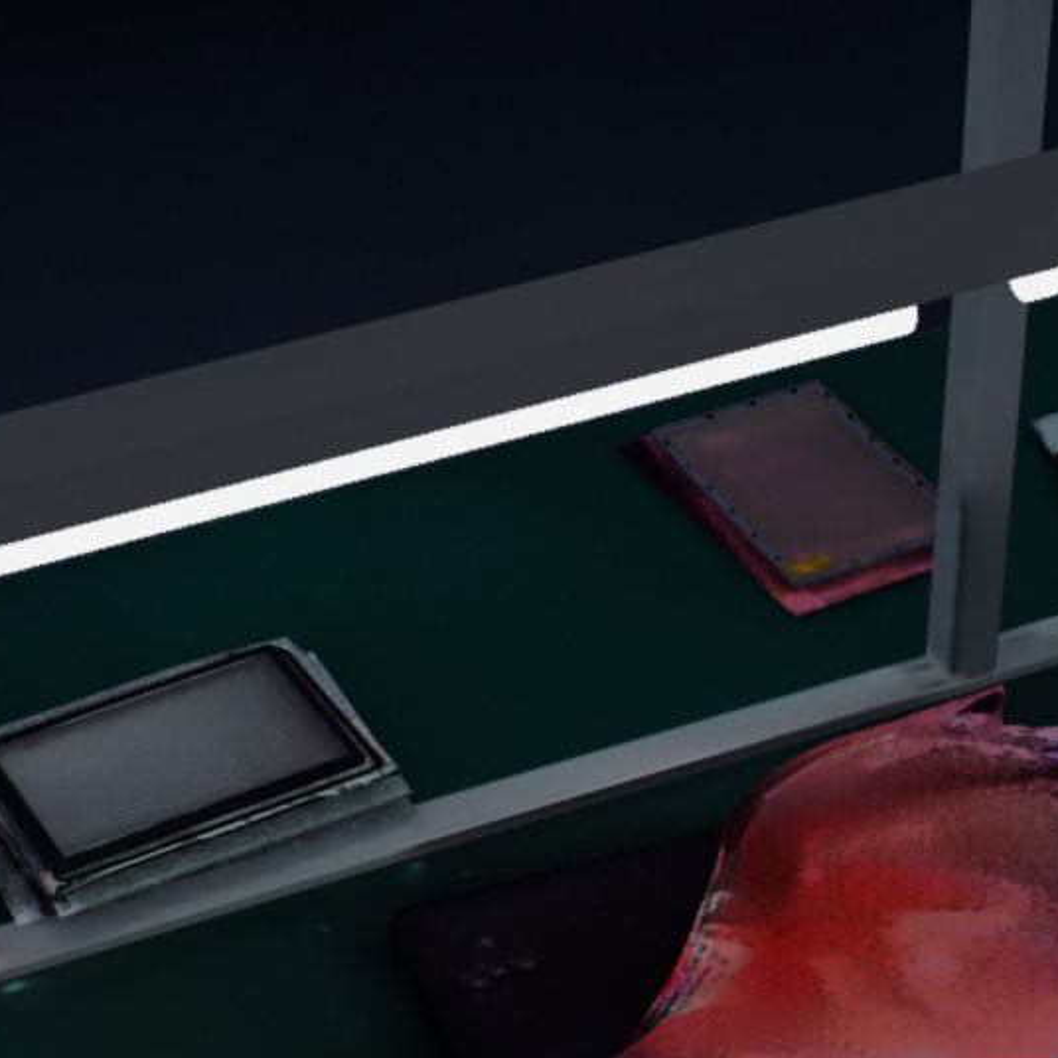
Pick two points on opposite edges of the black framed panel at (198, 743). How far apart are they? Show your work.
Physical size: about 24.4 cm
Endpoints: (10, 813), (319, 700)
Size in pixels = sqrt((319 - 10)^2 + (813 - 700)^2) = 329 px
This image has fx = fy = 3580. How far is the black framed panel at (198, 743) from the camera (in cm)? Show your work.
Distance = focal length * physical size / size in pixels = 3580 * 24.4 / 329 = 265.5 cm
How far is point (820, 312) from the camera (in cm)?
154.7
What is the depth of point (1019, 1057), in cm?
228.6
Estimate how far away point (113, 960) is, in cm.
249.6
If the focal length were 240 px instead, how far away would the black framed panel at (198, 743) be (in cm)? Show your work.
Distance = focal length * physical size / size in pixels = 240 * 24.4 / 329 = 17.8 cm
